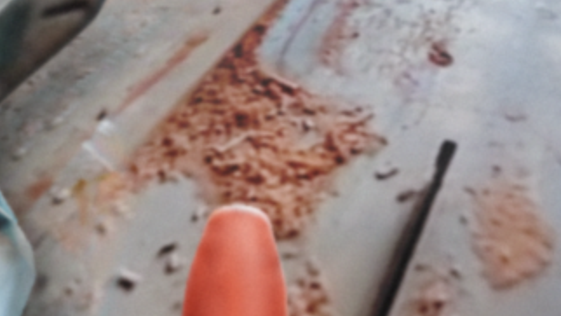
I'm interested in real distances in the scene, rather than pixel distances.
- What distance is there between pixel (13, 21) and pixel (7, 229)?
- 11.8 centimetres
- Next: pixel (13, 21) or pixel (262, 285), which is closer to the camera?
- Pixel (262, 285)
- From where this photo was taken, how far away is pixel (20, 18)?
- 26.4 centimetres
- Less than 12 centimetres from the camera: is that where pixel (7, 229) is?
- No
- how far pixel (20, 18) from pixel (262, 285)
- 21.6 centimetres
